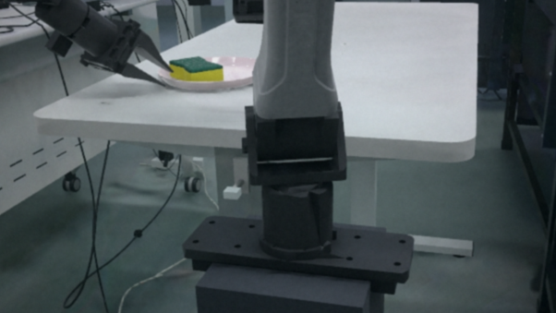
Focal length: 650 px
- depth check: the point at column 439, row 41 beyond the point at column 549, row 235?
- No
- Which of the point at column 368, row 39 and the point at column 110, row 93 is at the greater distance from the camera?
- The point at column 368, row 39
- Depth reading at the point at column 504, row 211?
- 2.30 m
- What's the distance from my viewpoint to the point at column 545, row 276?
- 1.66 m
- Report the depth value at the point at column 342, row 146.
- 0.55 m
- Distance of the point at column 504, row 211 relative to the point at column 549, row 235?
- 0.69 m
